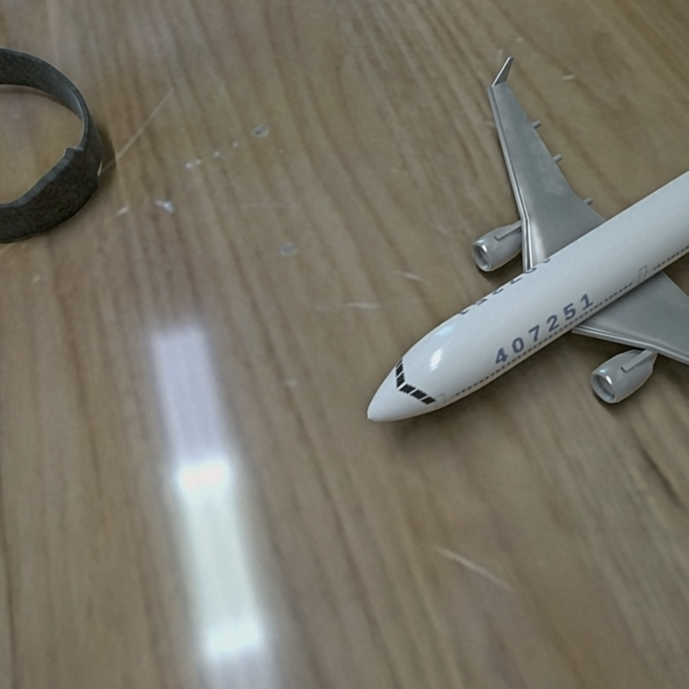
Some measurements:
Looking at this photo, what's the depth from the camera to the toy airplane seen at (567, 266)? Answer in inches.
Roughly 5.8 in
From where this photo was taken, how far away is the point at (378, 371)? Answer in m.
Roughly 0.165 m
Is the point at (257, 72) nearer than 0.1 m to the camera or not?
No
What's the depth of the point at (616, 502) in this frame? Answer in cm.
Roughly 14.7 cm
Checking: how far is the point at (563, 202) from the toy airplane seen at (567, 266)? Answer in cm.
Roughly 2.9 cm
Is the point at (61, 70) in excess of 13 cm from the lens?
Yes
